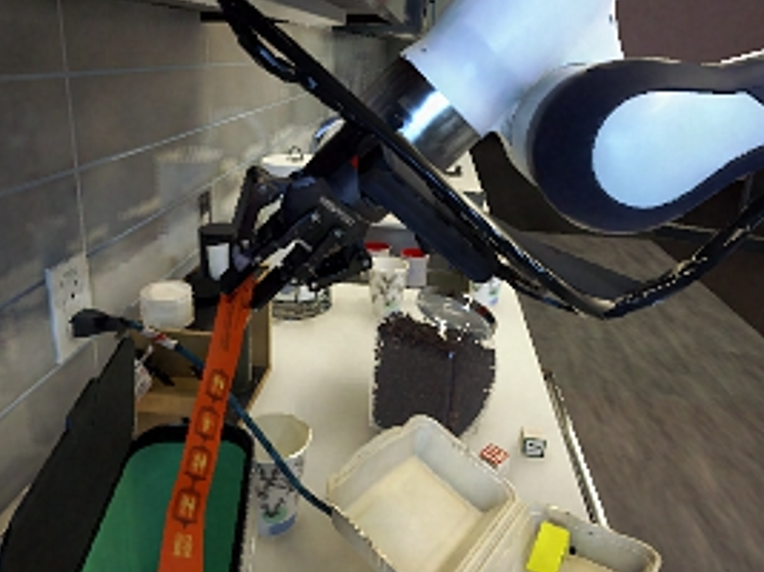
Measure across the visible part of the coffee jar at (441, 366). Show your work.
True size ≈ 19.3 cm
Edge pixels: (372, 362), (497, 370)
Size in pixels = √((497 - 372)² + (370 - 362)²) = 125 px
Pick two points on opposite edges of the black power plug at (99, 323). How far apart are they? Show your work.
True size ≈ 6.7 cm
Edge pixels: (71, 322), (131, 326)
Size in pixels = √((131 - 71)² + (326 - 322)²) = 60 px
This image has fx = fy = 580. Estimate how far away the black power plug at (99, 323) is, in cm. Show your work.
Distance = focal length · true size / size in pixels = 580 · 6.7 / 60 = 64.8 cm
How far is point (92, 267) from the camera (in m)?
0.695
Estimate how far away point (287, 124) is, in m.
1.590
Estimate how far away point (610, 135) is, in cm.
30.3
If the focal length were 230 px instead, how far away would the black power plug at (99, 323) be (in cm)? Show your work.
Distance = focal length · true size / size in pixels = 230 · 6.7 / 60 = 25.7 cm
